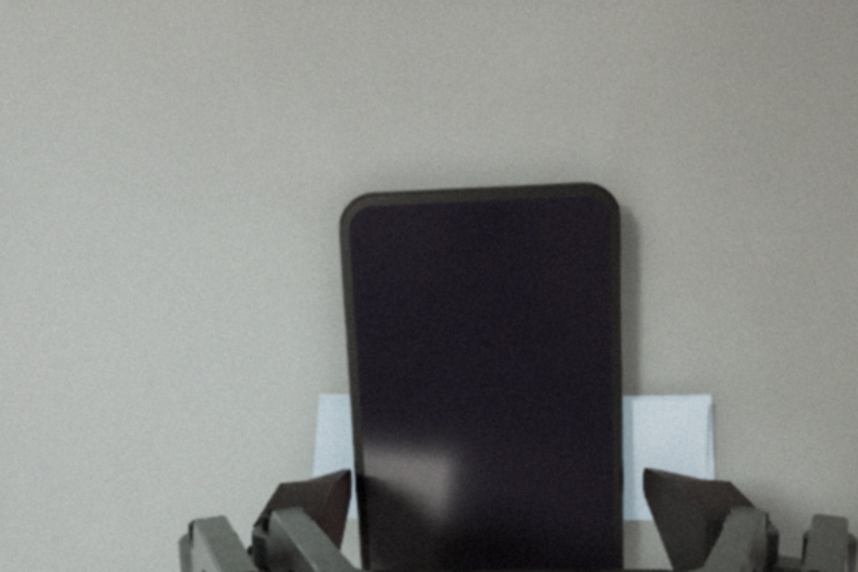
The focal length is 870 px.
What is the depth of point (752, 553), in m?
0.137
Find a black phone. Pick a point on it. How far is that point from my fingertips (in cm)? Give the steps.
Where the fingertips would meet: at (495, 474), depth ≈ 23.6 cm
Black phone: at (437, 402), depth ≈ 22.1 cm
Ahead = object depth − fingertip depth = 22.1 − 23.6 = -1.5 cm
Right of the fingertips ≈ -1.6 cm
Down from the fingertips ≈ -2.0 cm
Distance = √(ahead² + right² + down²) = √((-1.5)² + (-1.6)² + (-2.0)²) = 3.0 cm
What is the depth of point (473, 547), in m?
0.228
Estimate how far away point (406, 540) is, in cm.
22.8
